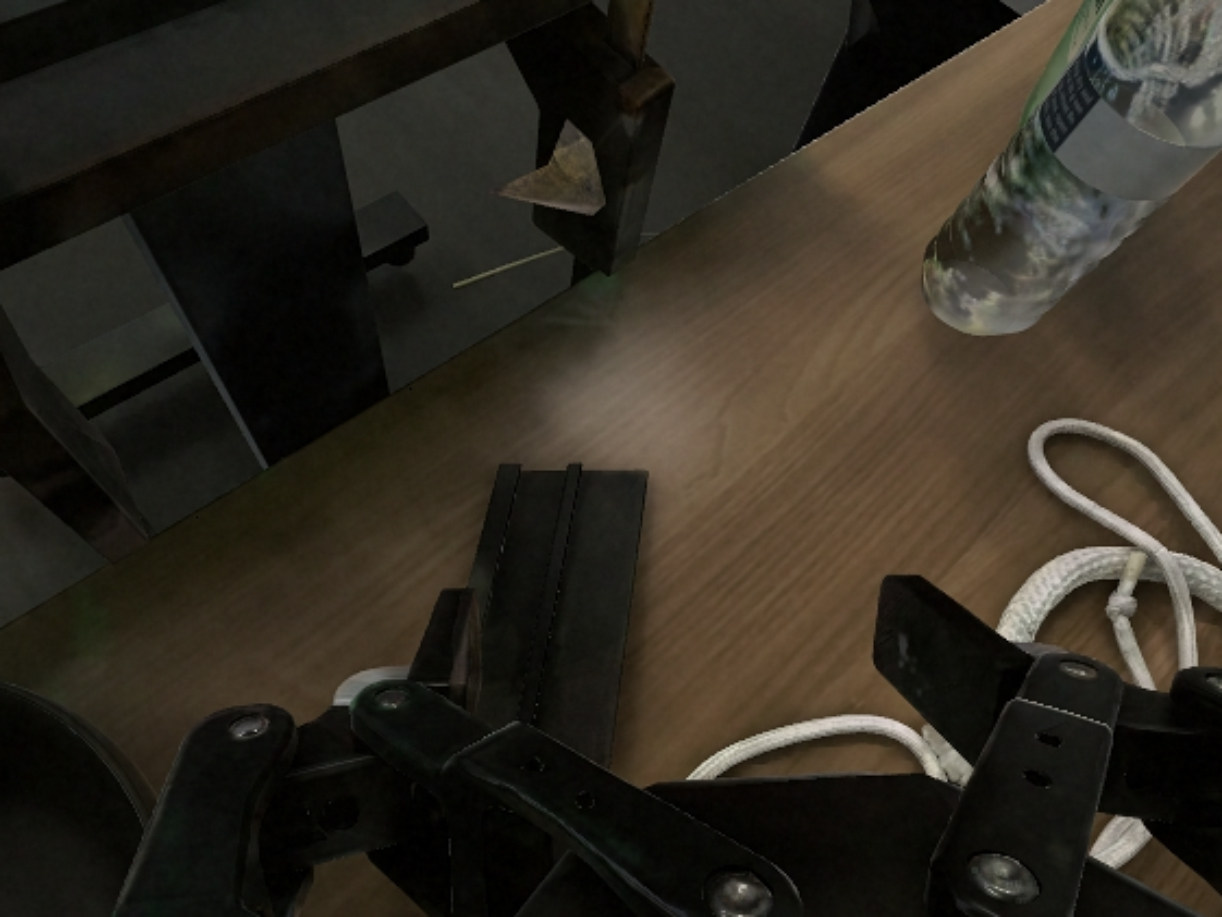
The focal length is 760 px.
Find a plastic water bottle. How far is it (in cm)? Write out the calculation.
Location: (1068, 192)
Edge pixels: (1043, 100), (1169, 196)
Size in pixels = √((1169 − 1043)² + (196 − 100)²) = 158 px
Actual size ≈ 6.1 cm
Distance = focal length × actual size / size in pixels = 760 × 6.1 / 158 = 29.3 cm
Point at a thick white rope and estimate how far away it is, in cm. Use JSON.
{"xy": [1046, 580], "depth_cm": 31.1}
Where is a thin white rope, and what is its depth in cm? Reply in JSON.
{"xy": [1118, 610], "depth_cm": 31.1}
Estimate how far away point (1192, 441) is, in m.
0.365
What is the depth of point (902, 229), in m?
0.407
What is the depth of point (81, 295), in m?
1.044
